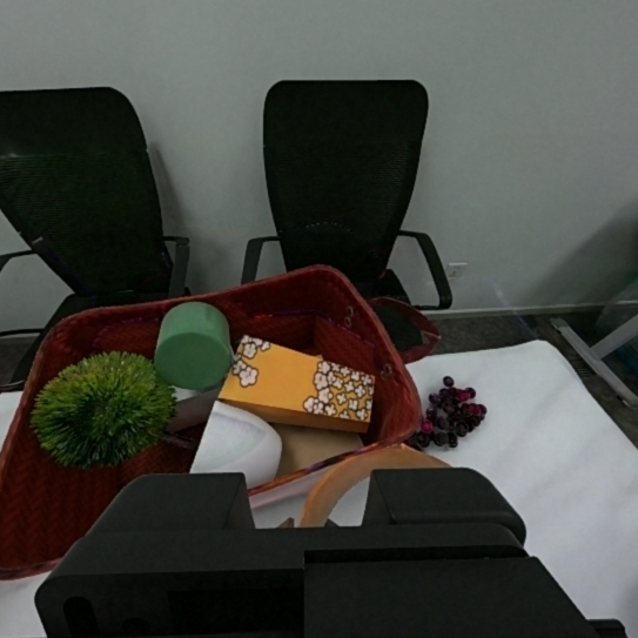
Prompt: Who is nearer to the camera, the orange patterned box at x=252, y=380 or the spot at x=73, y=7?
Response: the orange patterned box at x=252, y=380

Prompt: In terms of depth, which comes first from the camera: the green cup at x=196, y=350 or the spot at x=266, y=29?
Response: the green cup at x=196, y=350

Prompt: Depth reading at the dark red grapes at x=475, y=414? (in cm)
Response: 39.3 centimeters

